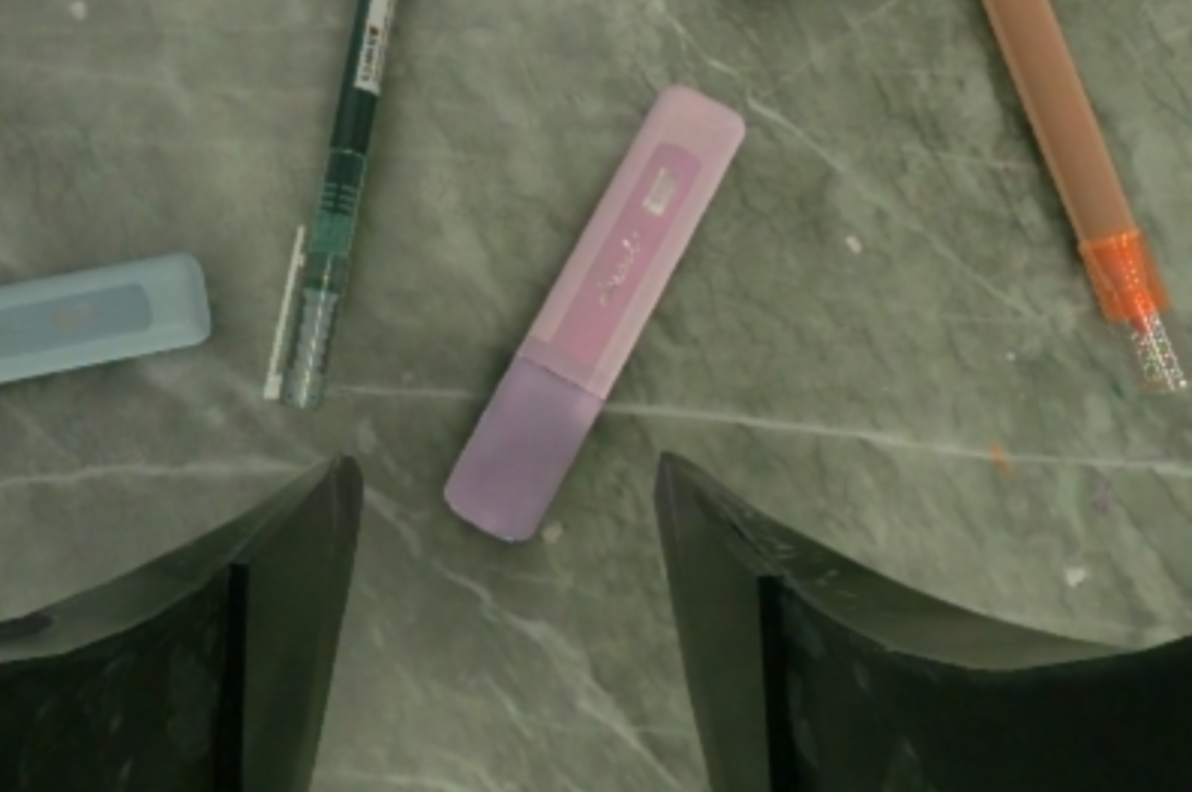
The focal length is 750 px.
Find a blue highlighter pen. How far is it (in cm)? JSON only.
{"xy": [169, 319], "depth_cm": 18.6}
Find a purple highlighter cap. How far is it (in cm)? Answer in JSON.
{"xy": [526, 460], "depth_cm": 17.5}
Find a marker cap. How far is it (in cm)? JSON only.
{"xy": [1172, 370], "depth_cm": 17.8}
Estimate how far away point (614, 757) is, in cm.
18.9
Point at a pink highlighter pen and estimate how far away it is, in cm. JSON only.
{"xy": [611, 304], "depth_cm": 17.9}
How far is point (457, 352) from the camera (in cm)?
19.7
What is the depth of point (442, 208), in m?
0.20
